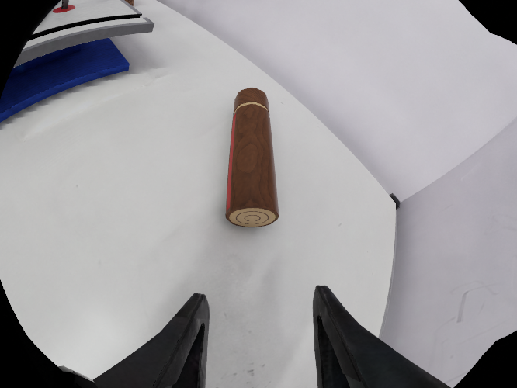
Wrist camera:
distance camera to the log at column 255, row 178 (mm) = 169
distance camera to the brown rounded block at column 249, row 95 (mm) = 238
distance camera to the spot at column 178, row 211 (mm) = 165
distance camera to the spot at column 380, row 266 (mm) = 264
distance camera to the spot at column 291, row 178 (mm) = 260
